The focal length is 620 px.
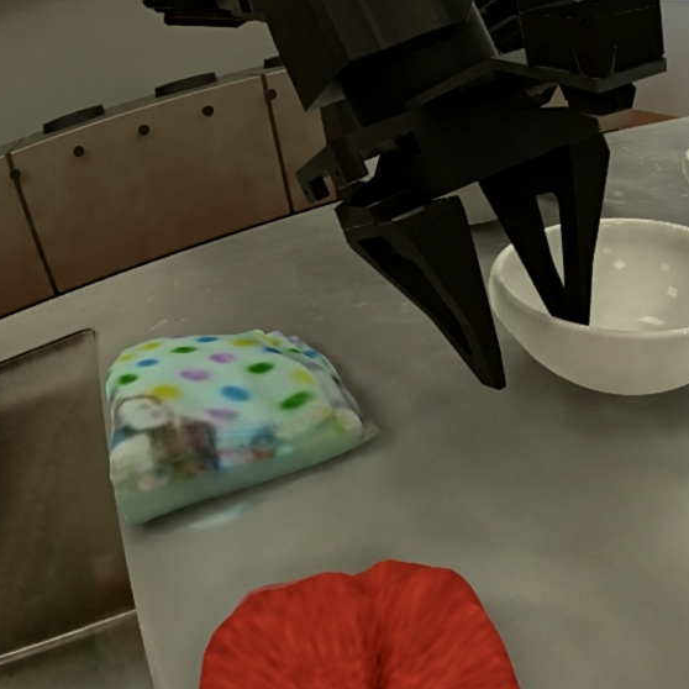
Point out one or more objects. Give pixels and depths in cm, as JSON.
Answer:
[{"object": "white bowl", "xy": [679, 301], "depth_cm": 27.3}, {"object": "colourful dotted cloth", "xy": [179, 385], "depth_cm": 25.4}]

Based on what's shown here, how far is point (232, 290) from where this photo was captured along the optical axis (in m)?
0.427

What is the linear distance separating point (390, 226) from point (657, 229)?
0.173 meters

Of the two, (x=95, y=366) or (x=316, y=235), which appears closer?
(x=95, y=366)

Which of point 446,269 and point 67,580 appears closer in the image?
point 446,269

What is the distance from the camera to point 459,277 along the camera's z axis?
190mm

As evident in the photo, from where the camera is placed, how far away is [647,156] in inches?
21.95

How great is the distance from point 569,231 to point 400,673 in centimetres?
15.5

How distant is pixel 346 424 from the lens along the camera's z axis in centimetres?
24.8

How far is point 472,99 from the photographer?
0.178 m

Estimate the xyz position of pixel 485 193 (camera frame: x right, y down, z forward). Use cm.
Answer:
(5.9, -6.4, 25.0)

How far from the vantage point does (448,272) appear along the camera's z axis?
187 millimetres

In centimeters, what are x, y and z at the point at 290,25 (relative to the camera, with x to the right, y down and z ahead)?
(-1.9, -10.9, 19.1)

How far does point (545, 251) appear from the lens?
0.238m

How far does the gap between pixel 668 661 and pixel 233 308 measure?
327 mm

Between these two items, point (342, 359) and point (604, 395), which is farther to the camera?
point (342, 359)

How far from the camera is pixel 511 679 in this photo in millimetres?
122

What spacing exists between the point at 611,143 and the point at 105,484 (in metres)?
0.611
